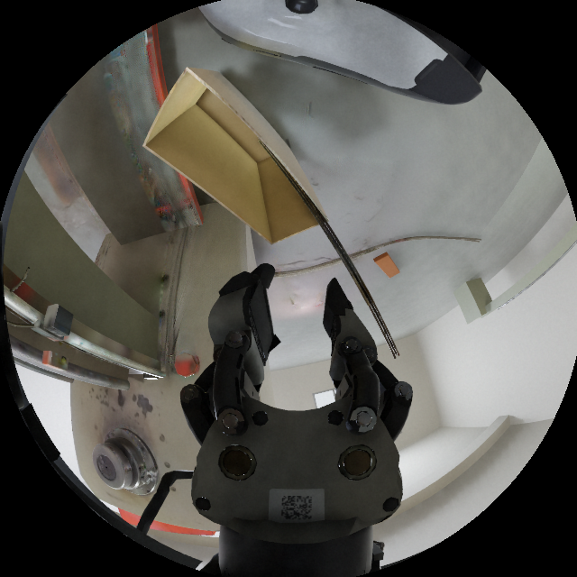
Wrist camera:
Q: What's the sideways correction so the jaws line up with the open carton @ x=227, y=170? Measure in cm.
A: To line the gripper up with the open carton @ x=227, y=170, it needs to move 16 cm left.
Q: Align with the surface at x=97, y=295: left or right?
A: Relative to my fingers, the surface at x=97, y=295 is on my left.
Q: How far to go forward till I'm level with the open carton @ x=227, y=170? Measure in cm.
A: Projected onto the approach axis, the distance from the fingertips to the open carton @ x=227, y=170 comes to 39 cm.
Q: Side of the surface at x=183, y=160 with respect to the end effector: left or right?
A: Measured against the claw, the surface at x=183, y=160 lies left.
Q: Is the surface at x=207, y=335 left or right of the robot hand?
A: The side of the gripper that the surface at x=207, y=335 is on is the left.
Q: Robot self-check: advance 7.8 cm in gripper direction; still short of the surface at x=207, y=335? Answer yes or no.
A: yes
Q: Range to the surface at x=183, y=160? Measure in cm.
A: The camera is separated from the surface at x=183, y=160 by 27 cm.
Q: How much more must the gripper move forward for its fingers to be level with the surface at x=97, y=295? Measure in cm.
A: The approach-axis offset between the TCP and the surface at x=97, y=295 is 7 cm.
